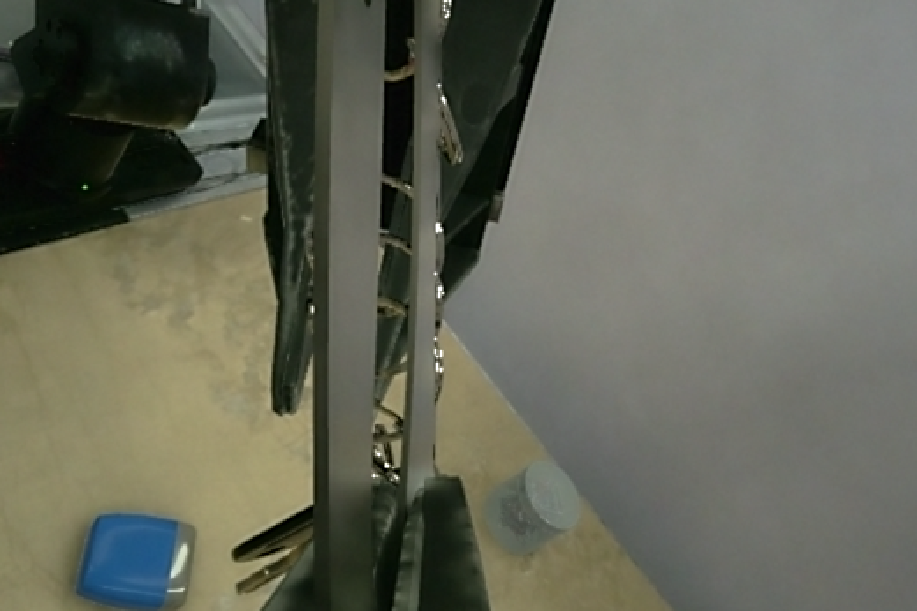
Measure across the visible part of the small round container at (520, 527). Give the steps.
Actual size ≈ 5.6 cm
Edge pixels: (496, 487), (533, 550)
Size in the image = √((533 - 496)² + (550 - 487)²) = 73 px
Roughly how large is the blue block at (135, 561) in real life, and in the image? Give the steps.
Actual size ≈ 4.8 cm
Edge pixels: (127, 610), (144, 514)
Size in the image = √((144 - 127)² + (610 - 514)²) = 97 px
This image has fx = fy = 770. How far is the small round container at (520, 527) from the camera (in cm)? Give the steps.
Depth = focal length · actual size / size in the image = 770 · 5.6 / 73 = 59.1 cm
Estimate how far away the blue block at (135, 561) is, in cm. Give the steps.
Depth = focal length · actual size / size in the image = 770 · 4.8 / 97 = 38.1 cm
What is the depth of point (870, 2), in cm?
52.6
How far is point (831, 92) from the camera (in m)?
0.552
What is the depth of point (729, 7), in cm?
56.7
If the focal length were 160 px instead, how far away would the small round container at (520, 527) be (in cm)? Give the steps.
Depth = focal length · actual size / size in the image = 160 · 5.6 / 73 = 12.3 cm
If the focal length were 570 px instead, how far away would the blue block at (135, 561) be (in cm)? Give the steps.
Depth = focal length · actual size / size in the image = 570 · 4.8 / 97 = 28.2 cm
